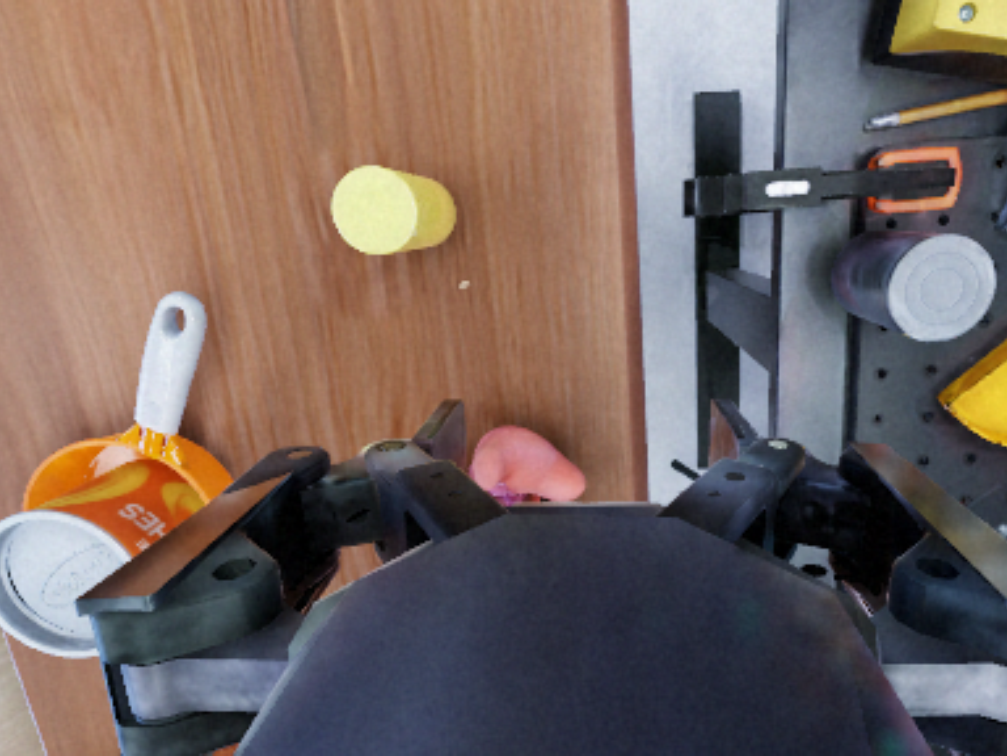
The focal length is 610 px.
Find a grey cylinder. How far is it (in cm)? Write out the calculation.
Position in the image: (892, 276)
Edges: (831, 286), (996, 286)
Span in pixels = 996 - 831 = 165 px
Physical span: about 7.0 cm
Distance from the camera = focal length * physical span / span in pixels = 610 * 7.0 / 165 = 25.9 cm
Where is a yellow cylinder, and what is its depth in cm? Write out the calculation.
Position in the image: (394, 216)
Edges: (394, 171), (394, 251)
Span in pixels = 251 - 171 = 80 px
Physical span: about 2.6 cm
Distance from the camera = focal length * physical span / span in pixels = 610 * 2.6 / 80 = 19.8 cm
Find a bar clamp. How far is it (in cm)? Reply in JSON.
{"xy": [927, 190], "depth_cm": 28.8}
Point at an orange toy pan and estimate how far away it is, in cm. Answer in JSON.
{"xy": [59, 471], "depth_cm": 27.9}
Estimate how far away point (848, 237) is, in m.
0.314
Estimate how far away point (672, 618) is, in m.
0.047
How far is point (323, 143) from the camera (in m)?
0.261
